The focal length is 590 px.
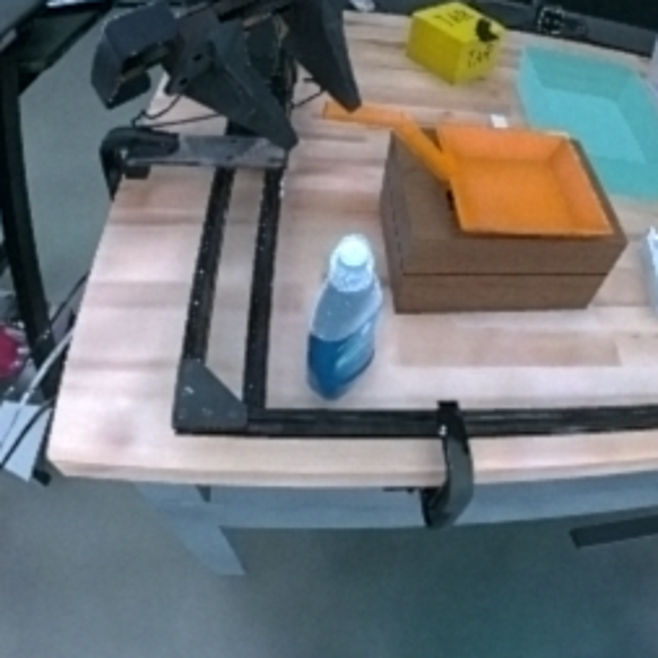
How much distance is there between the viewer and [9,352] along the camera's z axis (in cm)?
126.6

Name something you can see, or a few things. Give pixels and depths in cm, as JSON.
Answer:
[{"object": "orange square container", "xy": [557, 188], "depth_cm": 49.9}, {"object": "yellow box", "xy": [448, 48], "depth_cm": 73.1}, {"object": "green translucent bin", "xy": [576, 92], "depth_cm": 78.6}, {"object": "blue dish soap bottle", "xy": [334, 336], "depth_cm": 41.1}]

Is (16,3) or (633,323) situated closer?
(633,323)

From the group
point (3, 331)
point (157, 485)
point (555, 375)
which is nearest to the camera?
point (555, 375)

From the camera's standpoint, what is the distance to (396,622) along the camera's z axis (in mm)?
1135

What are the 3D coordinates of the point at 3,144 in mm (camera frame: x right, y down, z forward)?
(-462, -247, 715)

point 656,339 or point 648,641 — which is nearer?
point 656,339

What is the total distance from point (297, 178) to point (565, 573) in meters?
1.073

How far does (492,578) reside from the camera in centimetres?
118.9

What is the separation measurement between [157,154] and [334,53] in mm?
365

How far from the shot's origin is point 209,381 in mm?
474

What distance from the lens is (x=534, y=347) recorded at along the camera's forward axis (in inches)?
20.97

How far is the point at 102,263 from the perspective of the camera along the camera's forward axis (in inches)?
22.21

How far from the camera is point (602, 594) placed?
115.9 centimetres

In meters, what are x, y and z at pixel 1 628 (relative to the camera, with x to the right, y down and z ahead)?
(-0.754, 0.652, 1.069)

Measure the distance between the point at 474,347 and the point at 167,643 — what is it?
0.978 m

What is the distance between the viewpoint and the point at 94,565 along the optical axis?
1.172m

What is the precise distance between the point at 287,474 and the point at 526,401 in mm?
218
